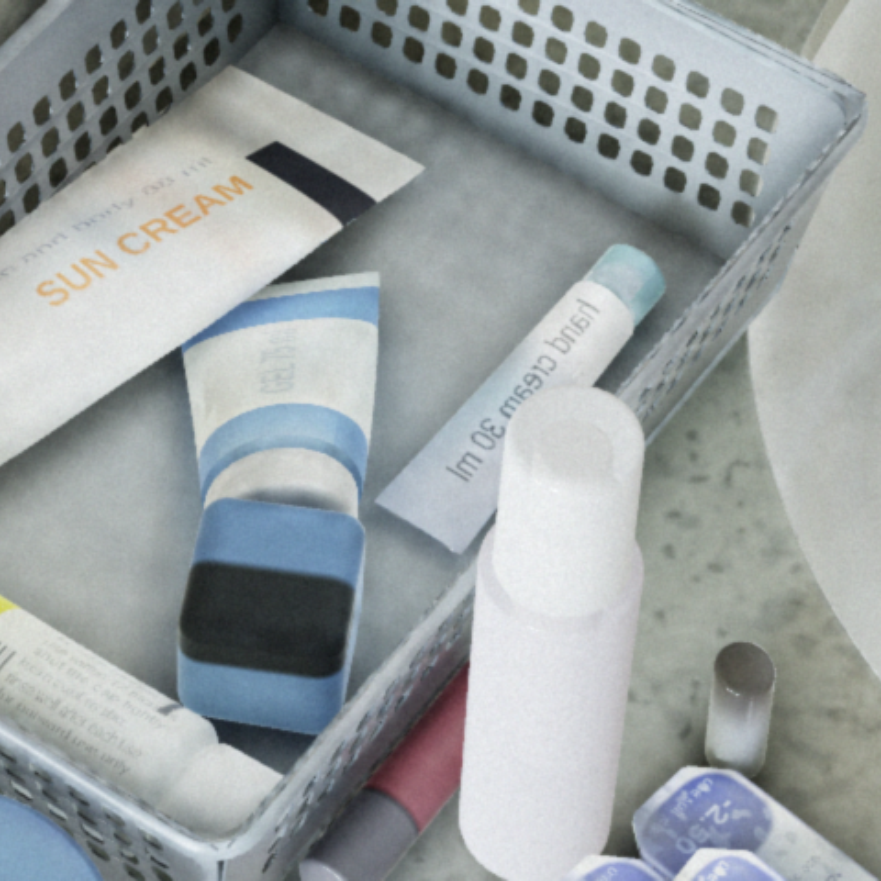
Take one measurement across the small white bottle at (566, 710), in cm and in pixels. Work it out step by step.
Real size ~ 2.9 cm
Endpoints: (468, 699), (623, 717)
Size in the image = sqrt((623 - 468)**2 + (717 - 699)**2) = 156 px
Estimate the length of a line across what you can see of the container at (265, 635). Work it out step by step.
Real size ~ 4.4 cm
Endpoints: (251, 724), (287, 505)
Size in the image = sqrt((287 - 251)**2 + (724 - 505)**2) = 222 px
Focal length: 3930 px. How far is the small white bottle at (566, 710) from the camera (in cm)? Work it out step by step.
Depth = focal length * real size / size in the image = 3930 * 2.9 / 156 = 73.1 cm
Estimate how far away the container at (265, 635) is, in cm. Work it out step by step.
Depth = focal length * real size / size in the image = 3930 * 4.4 / 222 = 77.9 cm
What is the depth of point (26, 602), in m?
0.795
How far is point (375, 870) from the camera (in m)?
0.756
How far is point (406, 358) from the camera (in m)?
0.837
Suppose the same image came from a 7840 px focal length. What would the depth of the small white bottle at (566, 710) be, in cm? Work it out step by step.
Depth = focal length * real size / size in the image = 7840 * 2.9 / 156 = 145.7 cm
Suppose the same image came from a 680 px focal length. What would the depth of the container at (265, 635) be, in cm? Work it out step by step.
Depth = focal length * real size / size in the image = 680 * 4.4 / 222 = 13.5 cm
